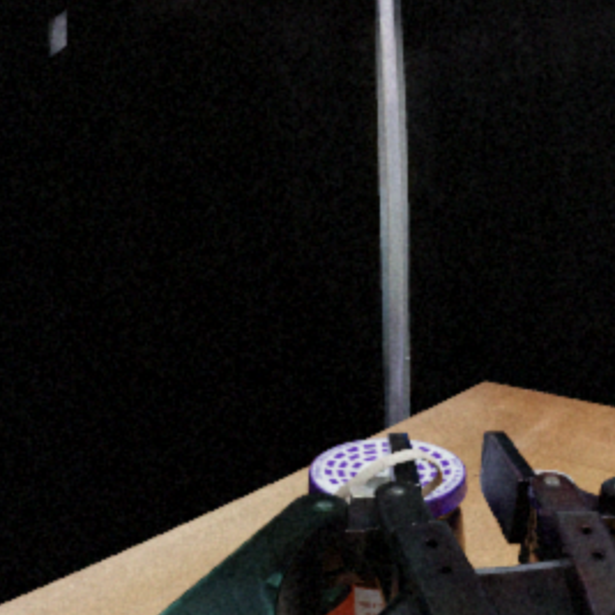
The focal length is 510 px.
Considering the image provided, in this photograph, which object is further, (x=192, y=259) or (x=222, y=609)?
(x=192, y=259)

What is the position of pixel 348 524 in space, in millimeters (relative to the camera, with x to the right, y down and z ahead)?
(9, 50, 110)

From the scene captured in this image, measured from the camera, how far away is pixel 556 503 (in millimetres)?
102

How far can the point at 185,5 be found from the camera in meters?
0.643

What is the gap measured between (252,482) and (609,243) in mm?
679

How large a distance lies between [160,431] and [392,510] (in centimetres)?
63.2

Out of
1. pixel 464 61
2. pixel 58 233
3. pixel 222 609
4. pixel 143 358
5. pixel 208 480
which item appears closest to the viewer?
pixel 222 609

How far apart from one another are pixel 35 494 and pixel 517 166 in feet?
2.769

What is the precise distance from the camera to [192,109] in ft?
2.210

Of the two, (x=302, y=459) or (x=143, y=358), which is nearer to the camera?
(x=143, y=358)

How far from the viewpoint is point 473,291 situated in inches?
33.02

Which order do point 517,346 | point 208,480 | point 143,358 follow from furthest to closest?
point 517,346, point 208,480, point 143,358

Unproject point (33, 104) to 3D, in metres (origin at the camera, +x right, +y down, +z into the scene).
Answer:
(-0.288, -0.224, 0.464)

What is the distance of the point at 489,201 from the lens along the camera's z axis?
2.701 ft

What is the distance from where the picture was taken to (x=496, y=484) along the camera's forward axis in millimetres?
140

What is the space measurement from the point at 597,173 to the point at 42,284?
767 millimetres

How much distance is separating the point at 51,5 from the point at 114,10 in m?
0.144

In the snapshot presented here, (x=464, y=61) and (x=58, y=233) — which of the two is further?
(x=464, y=61)

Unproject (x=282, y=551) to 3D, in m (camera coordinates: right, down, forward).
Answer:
(-0.006, 0.048, 0.094)

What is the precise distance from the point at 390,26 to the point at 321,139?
0.268 meters

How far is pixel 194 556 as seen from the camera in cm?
35.4

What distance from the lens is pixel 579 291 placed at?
28.34 inches

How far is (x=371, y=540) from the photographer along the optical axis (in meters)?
0.112
